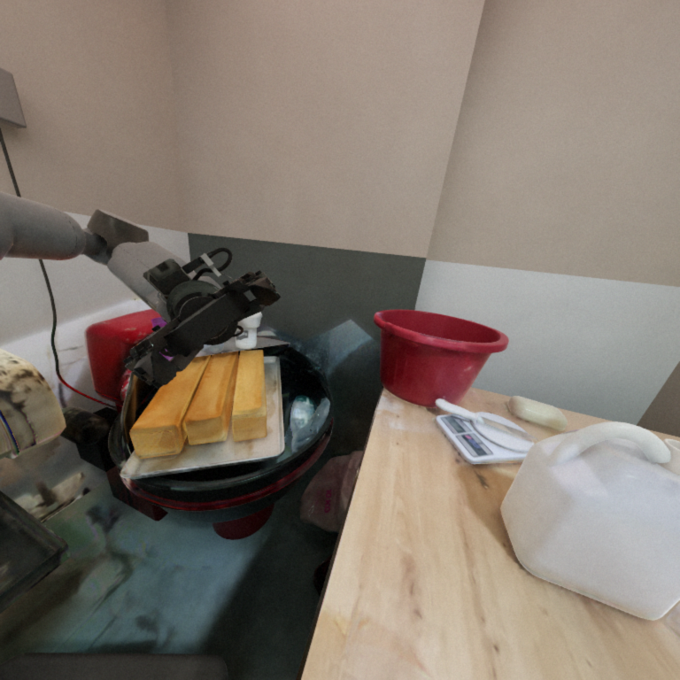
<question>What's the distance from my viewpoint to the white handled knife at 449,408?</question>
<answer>It's roughly 25.2 inches from the lens.</answer>
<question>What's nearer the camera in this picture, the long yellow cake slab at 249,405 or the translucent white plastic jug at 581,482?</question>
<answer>The translucent white plastic jug.</answer>
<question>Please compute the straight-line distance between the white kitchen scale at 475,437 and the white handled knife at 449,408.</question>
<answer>Just about 3.6 inches.</answer>
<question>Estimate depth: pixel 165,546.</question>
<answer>That's 39.7 inches.</answer>
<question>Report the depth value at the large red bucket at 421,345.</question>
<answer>25.2 inches.</answer>
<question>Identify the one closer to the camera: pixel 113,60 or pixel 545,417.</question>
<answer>Pixel 545,417 is closest.</answer>
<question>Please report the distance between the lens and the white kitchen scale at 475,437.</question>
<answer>Maybe 22.7 inches.</answer>
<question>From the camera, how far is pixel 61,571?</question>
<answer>Looks like 35.4 inches.</answer>
